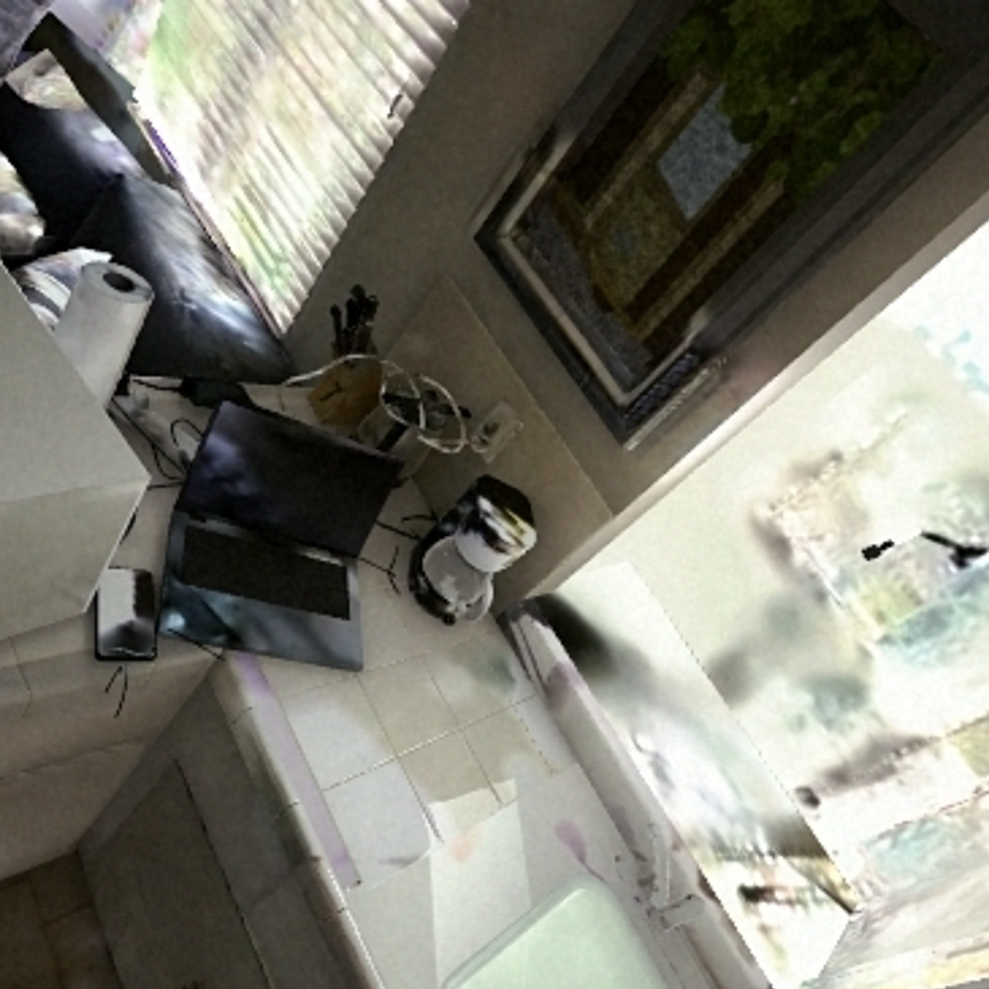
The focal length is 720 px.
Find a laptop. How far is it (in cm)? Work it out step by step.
Position in the image: (245, 592)
Endpoints: (254, 652), (301, 423)
Size in the image = √((301 − 254)² + (652 − 423)²) = 234 px
Actual size ≈ 37.4 cm
Distance from the camera = focal length × actual size ÷ size in the image = 720 × 37.4 ÷ 234 = 115.1 cm
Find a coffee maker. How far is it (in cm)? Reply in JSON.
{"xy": [497, 543], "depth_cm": 127.7}
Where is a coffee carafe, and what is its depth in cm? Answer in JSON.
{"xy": [470, 586], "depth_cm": 135.9}
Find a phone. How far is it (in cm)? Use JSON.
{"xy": [117, 602], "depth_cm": 102.3}
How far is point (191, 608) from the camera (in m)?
1.080
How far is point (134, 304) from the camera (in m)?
1.010
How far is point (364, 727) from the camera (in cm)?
116.3
